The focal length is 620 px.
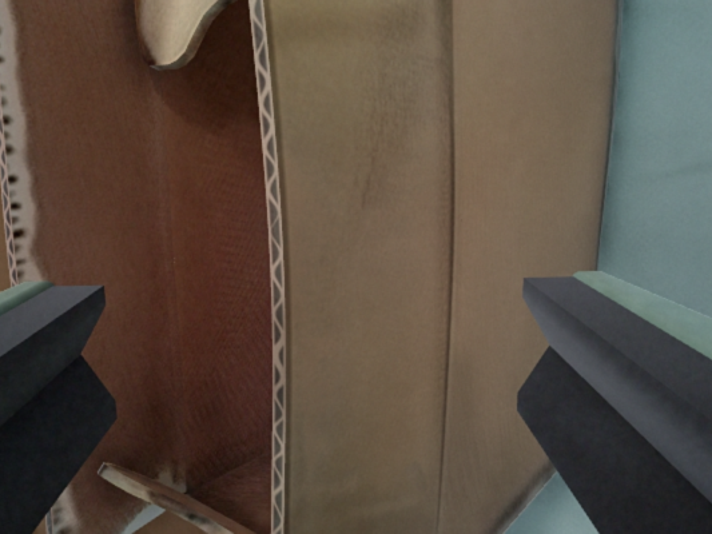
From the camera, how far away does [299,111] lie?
0.363ft

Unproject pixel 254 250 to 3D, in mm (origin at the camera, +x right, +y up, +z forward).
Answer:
(-41, 7, 253)

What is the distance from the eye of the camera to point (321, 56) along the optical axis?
0.374ft

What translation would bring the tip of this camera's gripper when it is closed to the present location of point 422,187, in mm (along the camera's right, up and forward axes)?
(21, 29, 40)

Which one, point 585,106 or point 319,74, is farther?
point 585,106

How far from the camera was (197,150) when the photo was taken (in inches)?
8.86

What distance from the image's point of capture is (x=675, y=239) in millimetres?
252

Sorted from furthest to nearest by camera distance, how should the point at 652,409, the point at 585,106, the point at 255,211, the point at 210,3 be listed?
the point at 255,211
the point at 585,106
the point at 210,3
the point at 652,409

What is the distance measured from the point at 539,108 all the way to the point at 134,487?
168mm

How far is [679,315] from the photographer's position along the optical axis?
71mm

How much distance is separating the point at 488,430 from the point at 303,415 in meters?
0.090

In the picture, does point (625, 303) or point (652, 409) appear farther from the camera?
point (625, 303)

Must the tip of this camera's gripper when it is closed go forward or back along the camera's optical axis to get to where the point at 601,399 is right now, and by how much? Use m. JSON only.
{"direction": "back", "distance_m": 0.024}

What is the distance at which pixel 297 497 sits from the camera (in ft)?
0.401

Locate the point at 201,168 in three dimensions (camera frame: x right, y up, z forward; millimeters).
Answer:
(-57, 36, 227)

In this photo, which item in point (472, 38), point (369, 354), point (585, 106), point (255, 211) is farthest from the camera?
point (255, 211)

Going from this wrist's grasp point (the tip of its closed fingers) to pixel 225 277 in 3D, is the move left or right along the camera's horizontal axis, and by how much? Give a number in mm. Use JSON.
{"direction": "left", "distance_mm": 45}

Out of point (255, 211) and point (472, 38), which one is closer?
point (472, 38)

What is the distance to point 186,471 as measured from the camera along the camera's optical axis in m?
0.238

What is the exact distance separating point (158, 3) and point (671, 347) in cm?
18.0

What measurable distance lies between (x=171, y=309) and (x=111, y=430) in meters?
0.046

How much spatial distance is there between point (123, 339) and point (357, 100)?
0.126 m

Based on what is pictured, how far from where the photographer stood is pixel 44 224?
0.177m

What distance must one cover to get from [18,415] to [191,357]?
0.160 meters

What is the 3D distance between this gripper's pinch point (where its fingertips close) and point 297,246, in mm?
19

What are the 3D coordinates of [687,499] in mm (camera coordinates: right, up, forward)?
(30, -21, 58)

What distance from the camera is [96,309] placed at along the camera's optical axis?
3.46 inches
